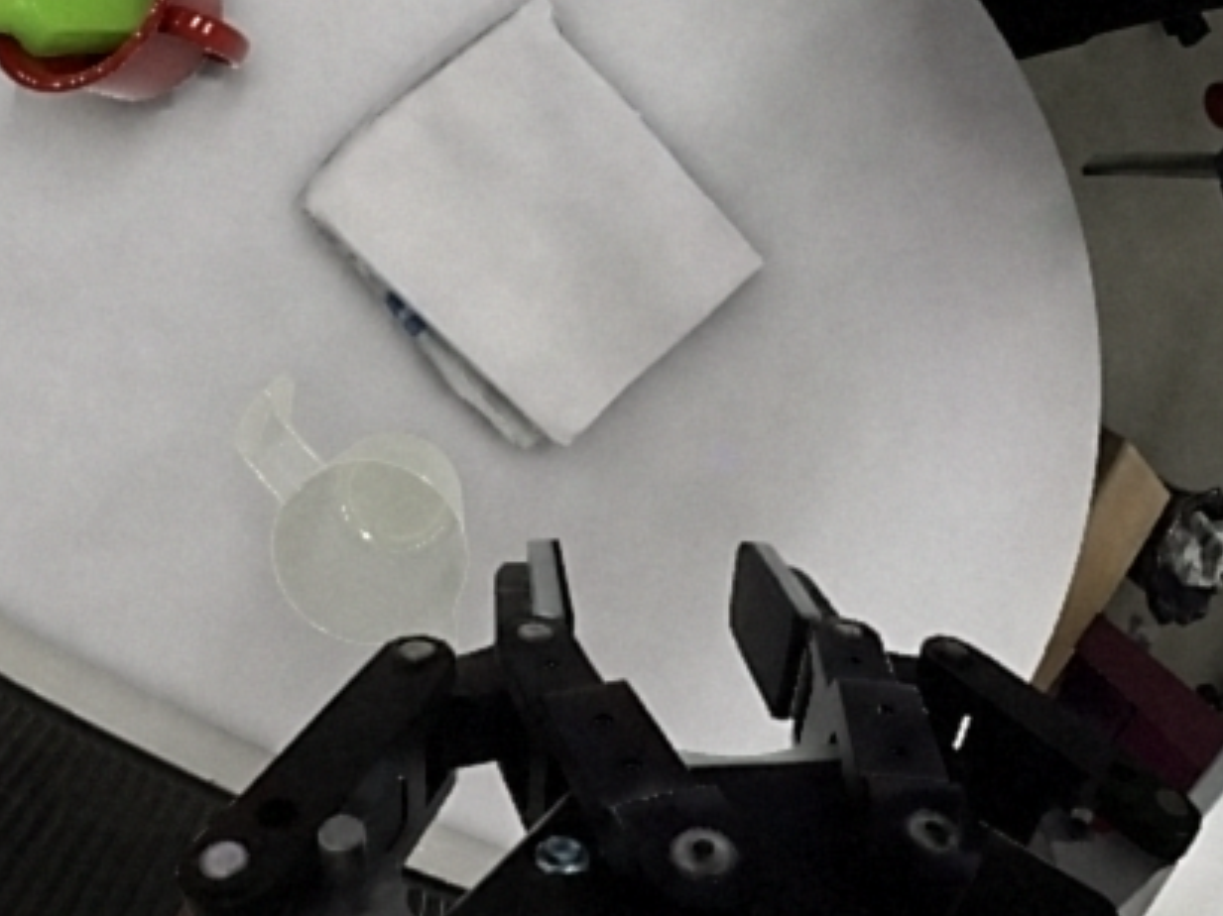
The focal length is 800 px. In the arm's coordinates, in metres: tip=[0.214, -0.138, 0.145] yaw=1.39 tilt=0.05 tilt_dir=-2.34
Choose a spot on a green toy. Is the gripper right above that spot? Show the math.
Green toy: at (84, 4)
Going straight down, the gripper lands at: (577, 405)
Offset right in the picture: about -0.209 m
Offset up in the picture: about 0.189 m
Picture right, in the arm's axes = (cos(yaw), sin(yaw)) = (cos(1.39), sin(1.39)) = (0.180, 0.984)
Picture up, in the arm's axes = (-sin(yaw), cos(yaw)) = (-0.984, 0.180)
Move = offset right * picture right + offset up * picture up = -0.209 * (0.180, 0.984) + 0.189 * (-0.984, 0.180) = (-0.224, -0.172) m
Target = tip + move = (0.214, -0.138) + (-0.224, -0.172) = (-0.010, -0.310) m
Length of the move = sqrt((-0.224)^2 + (-0.172)^2) = 0.282 m
Lined up (within 0.02 m)? 0.282 >= 0.02, so no
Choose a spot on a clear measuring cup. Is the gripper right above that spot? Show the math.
Clear measuring cup: at (370, 572)
Going straight down, the gripper lands at: (577, 405)
Offset right in the picture: about -0.097 m
Offset up in the picture: about -0.085 m
Picture right, in the arm's axes = (cos(yaw), sin(yaw)) = (cos(1.39), sin(1.39)) = (0.180, 0.984)
Picture up, in the arm's axes = (-sin(yaw), cos(yaw)) = (-0.984, 0.180)
Move = offset right * picture right + offset up * picture up = -0.097 * (0.180, 0.984) + (-0.085) * (-0.984, 0.180) = (0.066, -0.111) m
Target = tip + move = (0.214, -0.138) + (0.066, -0.111) = (0.280, -0.249) m
Length of the move = sqrt(0.066^2 + (-0.111)^2) = 0.129 m
Lined up (within 0.02 m)? 0.129 >= 0.02, so no
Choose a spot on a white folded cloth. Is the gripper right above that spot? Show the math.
White folded cloth: at (563, 269)
Going straight down, the gripper lands at: (577, 405)
Offset right in the picture: about -0.008 m
Offset up in the picture: about 0.061 m
Picture right, in the arm's axes = (cos(yaw), sin(yaw)) = (cos(1.39), sin(1.39)) = (0.180, 0.984)
Picture up, in the arm's axes = (-sin(yaw), cos(yaw)) = (-0.984, 0.180)
Move = offset right * picture right + offset up * picture up = -0.008 * (0.180, 0.984) + 0.061 * (-0.984, 0.180) = (-0.061, 0.003) m
Target = tip + move = (0.214, -0.138) + (-0.061, 0.003) = (0.153, -0.135) m
Length of the move = sqrt((-0.061)^2 + 0.003^2) = 0.061 m
Lined up (within 0.02 m)? 0.061 >= 0.02, so no
